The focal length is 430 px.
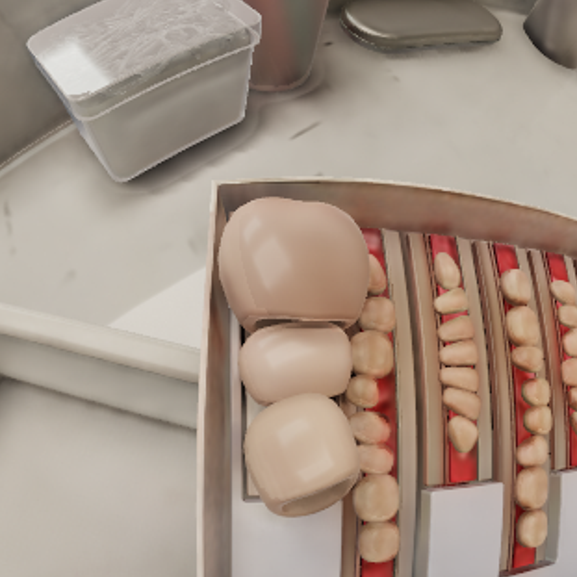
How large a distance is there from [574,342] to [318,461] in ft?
0.28

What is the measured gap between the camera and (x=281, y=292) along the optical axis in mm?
74

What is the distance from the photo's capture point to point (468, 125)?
300 millimetres

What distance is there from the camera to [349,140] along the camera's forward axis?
27.5 cm

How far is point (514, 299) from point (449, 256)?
0.80 inches

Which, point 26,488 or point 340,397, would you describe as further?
point 26,488

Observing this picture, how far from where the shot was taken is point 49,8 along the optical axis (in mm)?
181

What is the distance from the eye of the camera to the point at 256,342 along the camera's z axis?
0.250 ft

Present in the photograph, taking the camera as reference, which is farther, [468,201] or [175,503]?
[175,503]

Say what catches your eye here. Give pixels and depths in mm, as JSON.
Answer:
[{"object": "large beige tooth model", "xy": [308, 268], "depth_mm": 76}, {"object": "grey oval case", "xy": [397, 13], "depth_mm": 308}]

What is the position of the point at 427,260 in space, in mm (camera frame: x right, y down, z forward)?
(34, -8, 103)

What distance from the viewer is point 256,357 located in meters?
0.07

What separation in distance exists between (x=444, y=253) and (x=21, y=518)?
0.23m

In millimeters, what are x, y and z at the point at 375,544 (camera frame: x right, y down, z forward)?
(19, 49, 74)

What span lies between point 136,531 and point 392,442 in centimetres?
16.0

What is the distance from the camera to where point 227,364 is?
0.289 ft

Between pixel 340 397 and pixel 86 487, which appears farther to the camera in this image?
pixel 86 487

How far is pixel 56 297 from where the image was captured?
21.6cm
